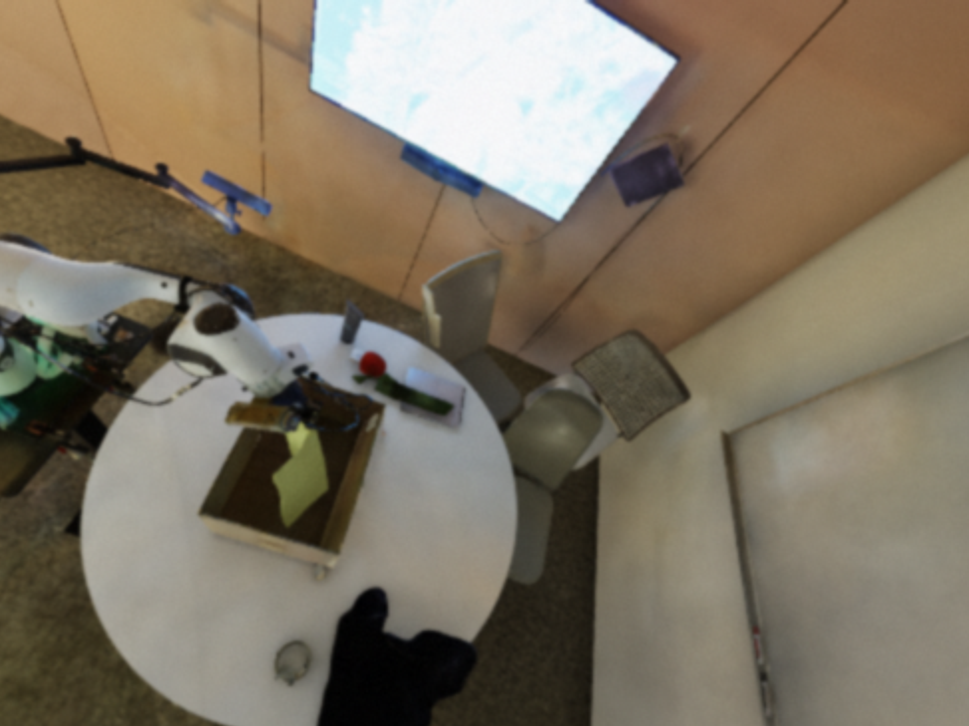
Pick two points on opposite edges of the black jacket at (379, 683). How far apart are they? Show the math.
Actual size ≈ 32.6 cm
Opposite edges: (330, 653), (431, 715)
Size in the image = √((431 - 330)² + (715 - 653)²) = 119 px
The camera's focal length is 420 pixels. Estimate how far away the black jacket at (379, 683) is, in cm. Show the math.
Depth = focal length × actual size / size in the image = 420 × 32.6 / 119 = 115.1 cm
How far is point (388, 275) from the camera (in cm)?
262.2
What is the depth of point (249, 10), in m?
1.649
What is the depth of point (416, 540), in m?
1.451
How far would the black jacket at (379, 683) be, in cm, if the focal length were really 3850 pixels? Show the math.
Depth = focal length × actual size / size in the image = 3850 × 32.6 / 119 = 1054.7 cm
